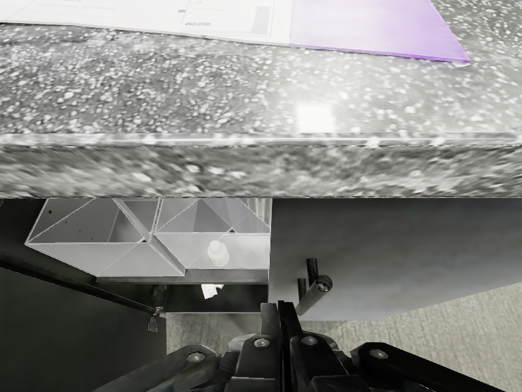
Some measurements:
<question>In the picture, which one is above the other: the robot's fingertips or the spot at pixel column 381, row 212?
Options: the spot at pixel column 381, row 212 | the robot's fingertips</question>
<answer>the spot at pixel column 381, row 212</answer>
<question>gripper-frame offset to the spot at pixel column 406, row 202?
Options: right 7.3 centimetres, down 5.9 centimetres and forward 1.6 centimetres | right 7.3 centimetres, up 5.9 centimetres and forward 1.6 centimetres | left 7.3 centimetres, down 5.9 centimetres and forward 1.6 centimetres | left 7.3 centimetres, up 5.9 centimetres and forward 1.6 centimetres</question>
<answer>right 7.3 centimetres, up 5.9 centimetres and forward 1.6 centimetres</answer>
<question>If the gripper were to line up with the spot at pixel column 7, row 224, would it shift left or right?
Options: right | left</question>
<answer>left</answer>
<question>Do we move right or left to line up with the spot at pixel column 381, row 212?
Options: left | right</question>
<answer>right</answer>
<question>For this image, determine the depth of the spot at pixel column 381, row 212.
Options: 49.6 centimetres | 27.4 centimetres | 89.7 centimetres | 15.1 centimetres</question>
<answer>15.1 centimetres</answer>
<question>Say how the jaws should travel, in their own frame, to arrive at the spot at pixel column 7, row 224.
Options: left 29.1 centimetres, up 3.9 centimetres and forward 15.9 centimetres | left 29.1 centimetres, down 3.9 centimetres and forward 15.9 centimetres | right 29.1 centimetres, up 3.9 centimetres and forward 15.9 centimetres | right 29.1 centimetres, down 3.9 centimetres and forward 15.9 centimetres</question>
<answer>left 29.1 centimetres, up 3.9 centimetres and forward 15.9 centimetres</answer>
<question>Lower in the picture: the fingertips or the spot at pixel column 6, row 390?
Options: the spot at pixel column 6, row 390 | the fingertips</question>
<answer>the spot at pixel column 6, row 390</answer>
